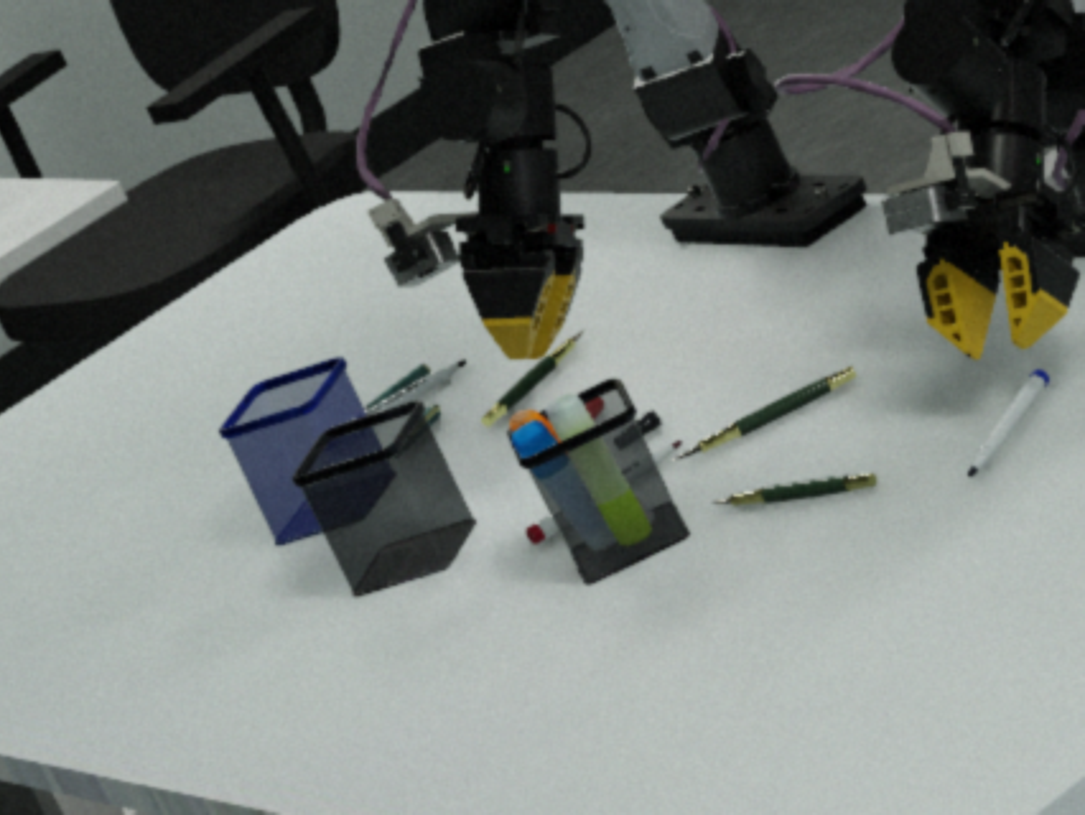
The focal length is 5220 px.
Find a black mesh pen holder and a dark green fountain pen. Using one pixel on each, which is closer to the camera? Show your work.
Black mesh pen holder: pixel (579, 472), depth: about 343.5 cm
Dark green fountain pen: pixel (533, 380), depth: about 388.2 cm
Comparison: 343.5 < 388.2
Answer: black mesh pen holder
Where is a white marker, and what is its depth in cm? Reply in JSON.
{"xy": [1020, 411], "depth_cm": 337.3}
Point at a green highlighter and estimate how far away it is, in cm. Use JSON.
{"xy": [574, 421], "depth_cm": 342.3}
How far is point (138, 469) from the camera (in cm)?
414.5
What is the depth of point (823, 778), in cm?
300.3
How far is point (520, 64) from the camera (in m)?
3.574
